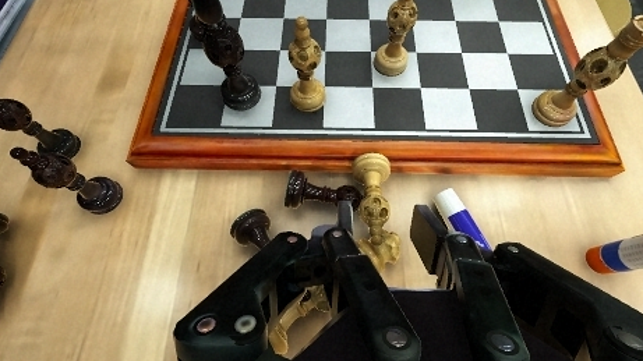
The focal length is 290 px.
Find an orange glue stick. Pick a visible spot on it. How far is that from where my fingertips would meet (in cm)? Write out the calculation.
Where the fingertips would meet: pixel (381, 216), depth ≈ 16.8 cm
Orange glue stick: pixel (601, 259), depth ≈ 19.5 cm
Forward = object depth - fingertip depth = 19.5 - 16.8 = 2.7 cm
Right of the fingertips ≈ 15.3 cm
Down from the fingertips ≈ 3.1 cm
Distance = sqrt(forward^2 + right^2 + down^2) = sqrt(2.7^2 + 15.3^2 + 3.1^2) = 15.8 cm
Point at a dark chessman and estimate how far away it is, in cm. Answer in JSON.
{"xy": [296, 180], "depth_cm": 19.8}
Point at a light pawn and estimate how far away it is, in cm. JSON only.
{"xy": [378, 211], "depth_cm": 18.3}
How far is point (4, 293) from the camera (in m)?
0.197
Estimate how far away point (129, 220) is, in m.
0.216
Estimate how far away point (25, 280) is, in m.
0.200
